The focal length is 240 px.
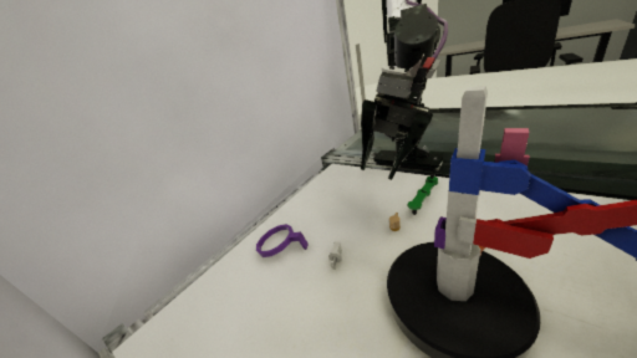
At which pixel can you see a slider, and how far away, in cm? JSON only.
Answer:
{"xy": [460, 177], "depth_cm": 25.4}

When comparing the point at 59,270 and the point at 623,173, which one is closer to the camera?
the point at 59,270

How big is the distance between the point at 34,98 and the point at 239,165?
1.196 ft

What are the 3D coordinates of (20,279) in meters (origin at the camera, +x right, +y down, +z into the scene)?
(-0.453, 0.152, 0.372)

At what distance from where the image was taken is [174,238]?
54.2cm

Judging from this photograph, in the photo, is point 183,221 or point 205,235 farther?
point 205,235

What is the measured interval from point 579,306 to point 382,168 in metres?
0.52

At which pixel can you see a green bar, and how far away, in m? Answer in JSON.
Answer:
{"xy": [422, 194], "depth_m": 0.579}

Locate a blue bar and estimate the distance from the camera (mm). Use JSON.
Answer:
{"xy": [541, 194], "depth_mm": 232}

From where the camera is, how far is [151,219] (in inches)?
19.67

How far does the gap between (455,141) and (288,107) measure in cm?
57.2

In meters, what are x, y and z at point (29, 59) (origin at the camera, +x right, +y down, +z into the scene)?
(-0.413, -0.171, 0.349)

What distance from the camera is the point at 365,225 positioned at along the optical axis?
1.828 ft

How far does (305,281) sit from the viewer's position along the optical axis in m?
0.46

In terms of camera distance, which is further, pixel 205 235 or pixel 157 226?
pixel 205 235

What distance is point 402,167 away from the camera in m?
0.76

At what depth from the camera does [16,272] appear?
368mm

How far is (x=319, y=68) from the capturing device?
841 mm

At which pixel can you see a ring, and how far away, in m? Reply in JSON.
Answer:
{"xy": [264, 254], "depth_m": 0.514}

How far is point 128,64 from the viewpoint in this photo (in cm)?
43.7

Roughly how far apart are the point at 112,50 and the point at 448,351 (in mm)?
672

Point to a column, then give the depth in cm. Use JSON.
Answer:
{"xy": [451, 228], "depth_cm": 29.3}

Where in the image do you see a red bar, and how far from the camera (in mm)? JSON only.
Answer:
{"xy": [625, 216], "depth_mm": 200}
